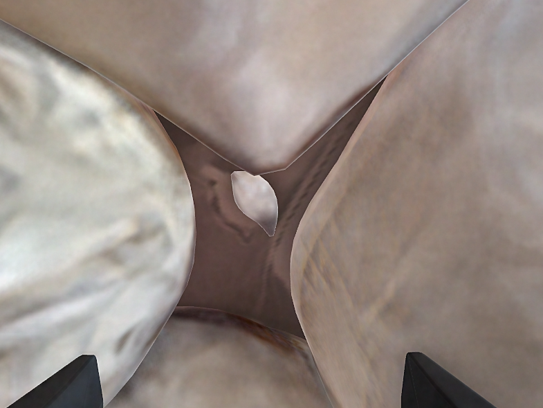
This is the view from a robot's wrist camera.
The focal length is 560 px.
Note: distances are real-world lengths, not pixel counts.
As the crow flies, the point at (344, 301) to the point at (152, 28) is 0.091 meters.
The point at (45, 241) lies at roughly 0.131 meters from the camera.
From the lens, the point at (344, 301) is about 0.161 meters away.
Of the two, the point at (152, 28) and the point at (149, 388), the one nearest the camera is the point at (152, 28).
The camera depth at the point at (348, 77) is 0.140 meters.
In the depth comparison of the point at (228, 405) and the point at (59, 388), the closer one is the point at (59, 388).
